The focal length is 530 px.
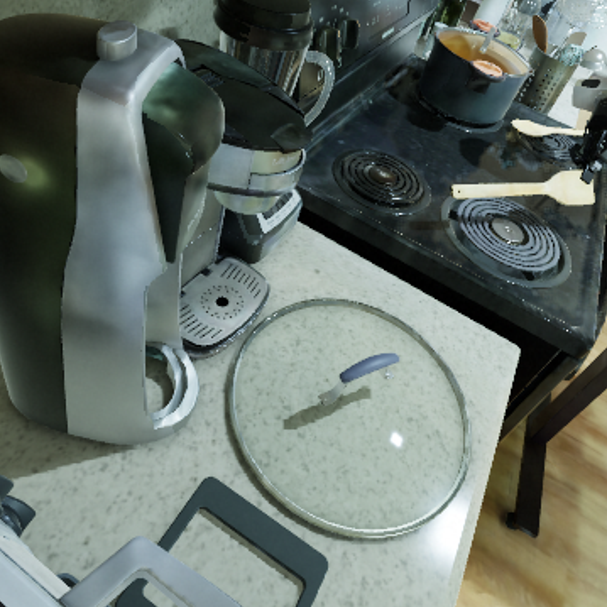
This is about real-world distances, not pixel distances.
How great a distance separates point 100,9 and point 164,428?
44.8cm

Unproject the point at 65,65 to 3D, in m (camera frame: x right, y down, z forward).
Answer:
(-0.141, -0.142, 0.299)

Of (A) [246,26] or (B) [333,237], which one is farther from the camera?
(B) [333,237]

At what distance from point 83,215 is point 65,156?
0.05 m

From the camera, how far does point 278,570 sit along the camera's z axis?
0.56 m

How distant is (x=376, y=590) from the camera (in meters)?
0.57

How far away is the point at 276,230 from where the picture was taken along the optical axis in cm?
78.3

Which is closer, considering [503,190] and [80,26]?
[80,26]

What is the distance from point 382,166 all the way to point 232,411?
1.778ft

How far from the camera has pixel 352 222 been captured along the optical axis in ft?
2.81

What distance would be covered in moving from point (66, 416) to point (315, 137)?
2.098 ft

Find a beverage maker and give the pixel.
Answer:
[119,103]

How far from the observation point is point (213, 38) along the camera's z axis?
0.73 meters

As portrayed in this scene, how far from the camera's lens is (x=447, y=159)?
3.440 feet

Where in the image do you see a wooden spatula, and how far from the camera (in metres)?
(572, 185), 0.905 metres

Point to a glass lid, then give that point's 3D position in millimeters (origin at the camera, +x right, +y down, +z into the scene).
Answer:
[377,460], at (85, 168, 630)

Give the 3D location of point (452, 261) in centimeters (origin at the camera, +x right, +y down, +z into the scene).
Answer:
(24.1, -7.3, 84.8)

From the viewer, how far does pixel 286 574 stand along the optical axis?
0.56 m

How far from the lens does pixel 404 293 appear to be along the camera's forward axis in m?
0.84

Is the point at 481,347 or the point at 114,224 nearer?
the point at 114,224
